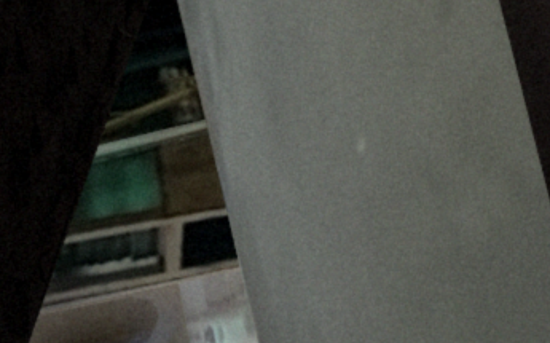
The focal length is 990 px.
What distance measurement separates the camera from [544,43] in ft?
0.229

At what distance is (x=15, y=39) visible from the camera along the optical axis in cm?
5.6

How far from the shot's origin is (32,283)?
6.0 cm

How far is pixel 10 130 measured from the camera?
0.184ft

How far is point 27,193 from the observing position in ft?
0.186

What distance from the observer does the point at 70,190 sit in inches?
2.61

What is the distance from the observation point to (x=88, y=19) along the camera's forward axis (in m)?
0.069
